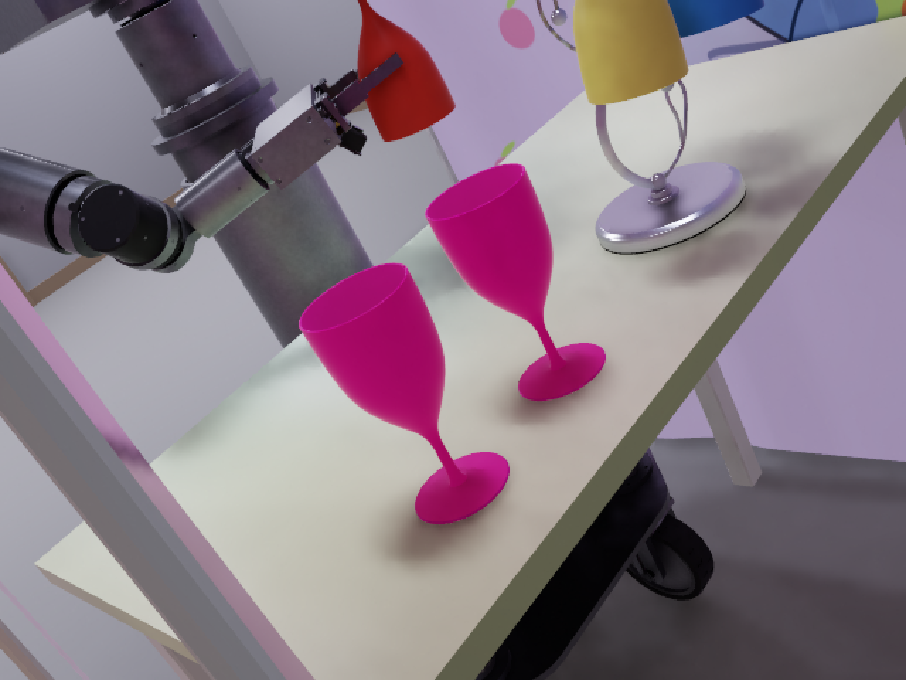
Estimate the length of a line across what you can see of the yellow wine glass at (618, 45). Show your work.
Real span ≈ 7.8 cm
Edge pixels: (577, 56), (677, 31)
Apparent span = √((677 - 577)² + (56 - 31)²) = 103 px
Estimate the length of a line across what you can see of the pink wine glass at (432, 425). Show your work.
Real span ≈ 18.5 cm
Edge pixels: (342, 280), (484, 507)
Apparent span = √((484 - 342)² + (507 - 280)²) = 268 px
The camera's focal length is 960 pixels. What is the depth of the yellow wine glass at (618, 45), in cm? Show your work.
Distance from the camera = focal length · real span / apparent span = 960 · 7.8 / 103 = 72.7 cm
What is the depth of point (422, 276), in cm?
109.4
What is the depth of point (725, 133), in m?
1.046
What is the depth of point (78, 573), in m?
0.855
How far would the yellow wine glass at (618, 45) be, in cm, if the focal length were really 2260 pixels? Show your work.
Distance from the camera = focal length · real span / apparent span = 2260 · 7.8 / 103 = 171.1 cm
